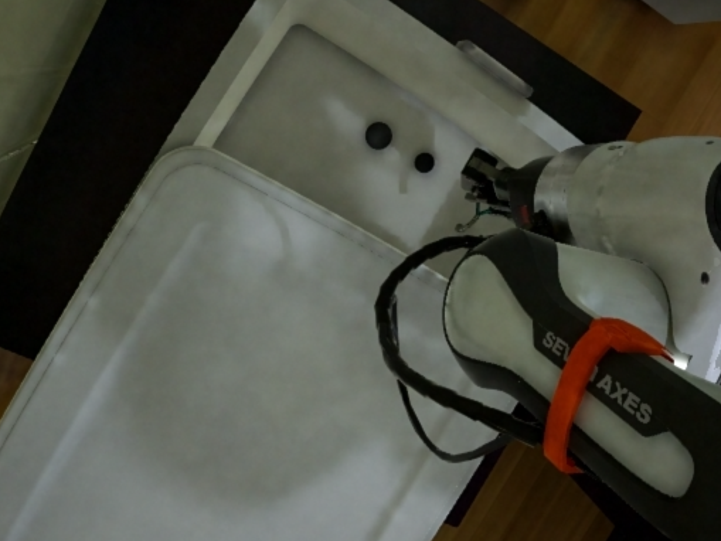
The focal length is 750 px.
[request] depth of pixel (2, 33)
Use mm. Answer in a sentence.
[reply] Pixel (2, 33) lies at roughly 472 millimetres from the camera.
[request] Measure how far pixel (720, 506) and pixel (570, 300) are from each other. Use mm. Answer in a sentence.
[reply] The actual distance between pixel (720, 506) and pixel (570, 300) is close to 135 millimetres.
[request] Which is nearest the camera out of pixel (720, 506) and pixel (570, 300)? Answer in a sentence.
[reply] Between pixel (720, 506) and pixel (570, 300), the one closer to the camera is pixel (720, 506).
